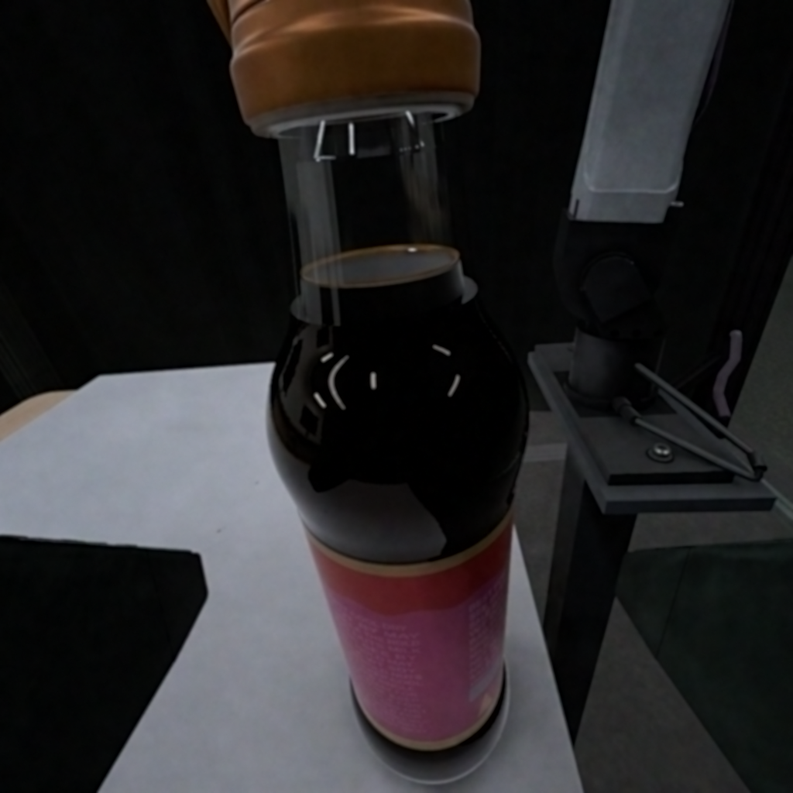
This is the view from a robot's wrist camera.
- lens-to-soy sauce bottle at 419,604 distance: 96 mm
- lateral and vertical TCP move to the soy sauce bottle at 419,604: Right by 2 mm and down by 23 mm
- fingertip-to-spot at 332,652 lateral offset: Left by 35 mm
- lateral and vertical TCP move to the spot at 418,615: Right by 2 mm and down by 28 mm
- the spot at 464,674 lateral side vs the fingertips: Right
- the spot at 332,652 observed depth: 198 mm
- Up or down in image to aim the fingers at the spot at 332,652: Down
